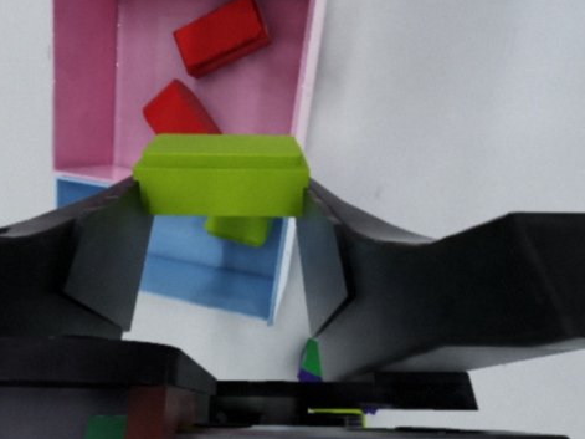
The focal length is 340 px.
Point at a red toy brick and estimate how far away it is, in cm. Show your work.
Pixel: (200, 51)
Endpoints: (181, 55), (263, 16)
Size in the image = sqrt((263 - 181)^2 + (55 - 16)^2) = 91 px
Physical size: about 6.4 cm
Distance from the camera = focal length * physical size / size in the image = 340 * 6.4 / 91 = 23.9 cm
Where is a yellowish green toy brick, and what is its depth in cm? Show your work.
Pixel: (261, 187)
Endpoints: (133, 174), (309, 176)
Size in the image = sqrt((309 - 133)^2 + (176 - 174)^2) = 176 px
Physical size: about 6.3 cm
Distance from the camera = focal length * physical size / size in the image = 340 * 6.3 / 176 = 12.2 cm
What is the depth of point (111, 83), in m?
0.28
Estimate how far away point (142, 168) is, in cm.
12.2
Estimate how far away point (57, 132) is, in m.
0.24
